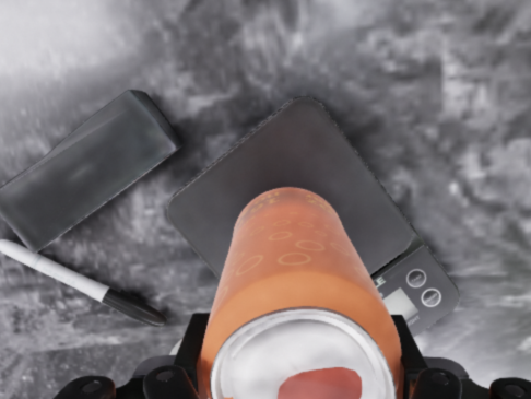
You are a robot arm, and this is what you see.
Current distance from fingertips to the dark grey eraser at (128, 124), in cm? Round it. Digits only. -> 19
